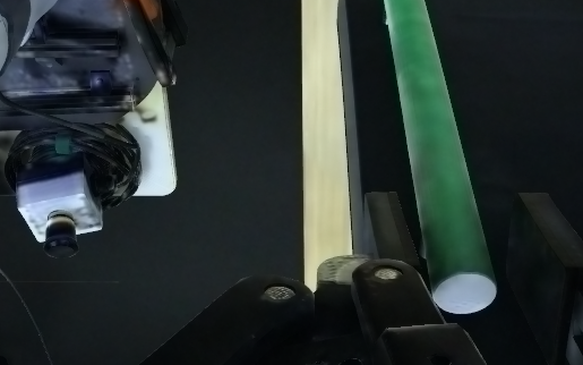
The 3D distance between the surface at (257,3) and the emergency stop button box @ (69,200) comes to 35.0 in.
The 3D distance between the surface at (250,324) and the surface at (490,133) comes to 6.0 in.
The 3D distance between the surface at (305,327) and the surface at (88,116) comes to 29.4 in.
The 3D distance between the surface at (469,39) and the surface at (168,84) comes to 20.2 in.
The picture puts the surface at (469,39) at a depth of 11.3 in.
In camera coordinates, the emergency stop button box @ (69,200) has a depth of 31.2 in.
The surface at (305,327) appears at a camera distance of 4.6 in.
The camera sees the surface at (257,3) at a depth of 61.7 in.
